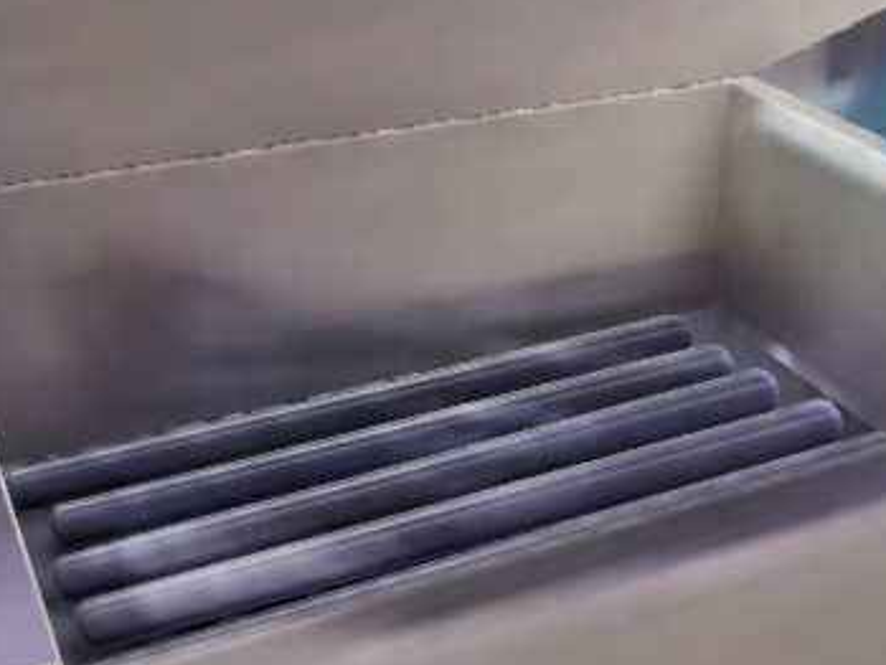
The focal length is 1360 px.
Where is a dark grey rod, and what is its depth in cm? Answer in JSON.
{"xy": [519, 513], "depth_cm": 19.8}
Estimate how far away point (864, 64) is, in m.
0.404
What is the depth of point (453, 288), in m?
0.240
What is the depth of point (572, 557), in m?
0.126
